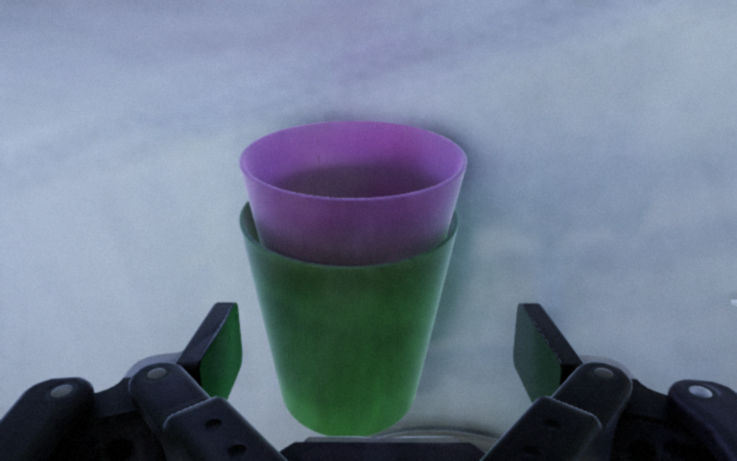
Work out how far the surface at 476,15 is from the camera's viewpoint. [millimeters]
179 millimeters
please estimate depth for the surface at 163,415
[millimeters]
103 millimeters
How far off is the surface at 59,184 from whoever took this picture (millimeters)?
290 millimeters
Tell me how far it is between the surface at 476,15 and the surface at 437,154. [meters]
0.049 meters
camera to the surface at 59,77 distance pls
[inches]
6.6 inches
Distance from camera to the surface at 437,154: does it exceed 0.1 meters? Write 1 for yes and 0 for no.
1
